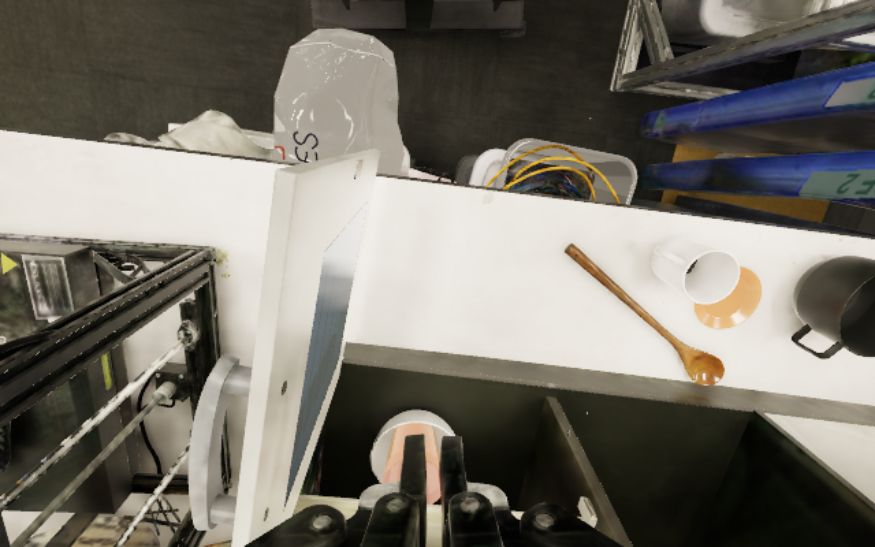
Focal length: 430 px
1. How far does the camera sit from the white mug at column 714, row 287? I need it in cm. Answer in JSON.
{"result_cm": 55.6}
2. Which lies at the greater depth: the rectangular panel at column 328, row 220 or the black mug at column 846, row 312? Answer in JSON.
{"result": "black mug"}
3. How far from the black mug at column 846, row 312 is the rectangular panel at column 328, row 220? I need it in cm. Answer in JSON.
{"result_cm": 79.2}
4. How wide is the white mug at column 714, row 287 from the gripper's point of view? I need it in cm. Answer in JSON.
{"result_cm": 6.8}
